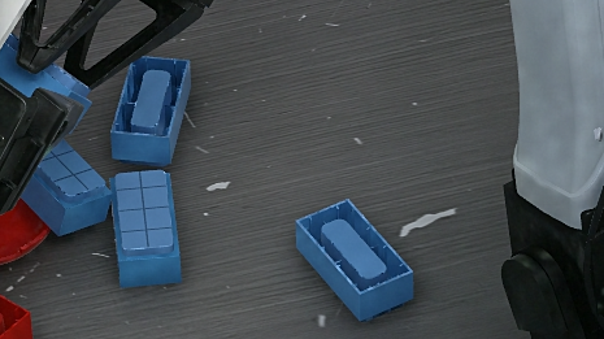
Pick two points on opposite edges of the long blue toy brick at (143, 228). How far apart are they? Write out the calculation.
Physical size ≈ 3.2 cm
Edge pixels: (114, 231), (176, 225)
Apparent size = sqrt((176 - 114)^2 + (231 - 225)^2) = 62 px
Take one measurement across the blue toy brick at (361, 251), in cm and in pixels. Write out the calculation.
Physical size ≈ 3.7 cm
Edge pixels: (327, 282), (381, 235)
Apparent size = sqrt((381 - 327)^2 + (282 - 235)^2) = 72 px
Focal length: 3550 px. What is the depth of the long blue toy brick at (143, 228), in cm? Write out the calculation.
Distance from the camera = focal length * physical size / apparent size = 3550 * 3.2 / 62 = 183.2 cm
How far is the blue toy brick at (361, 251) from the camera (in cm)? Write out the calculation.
Distance from the camera = focal length * physical size / apparent size = 3550 * 3.7 / 72 = 182.4 cm
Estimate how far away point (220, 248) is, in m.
1.846
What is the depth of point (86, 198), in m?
1.840
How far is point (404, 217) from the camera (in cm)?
185.7
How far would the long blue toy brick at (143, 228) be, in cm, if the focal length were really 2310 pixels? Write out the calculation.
Distance from the camera = focal length * physical size / apparent size = 2310 * 3.2 / 62 = 119.2 cm
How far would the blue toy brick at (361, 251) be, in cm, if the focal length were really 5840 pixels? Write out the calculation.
Distance from the camera = focal length * physical size / apparent size = 5840 * 3.7 / 72 = 300.1 cm
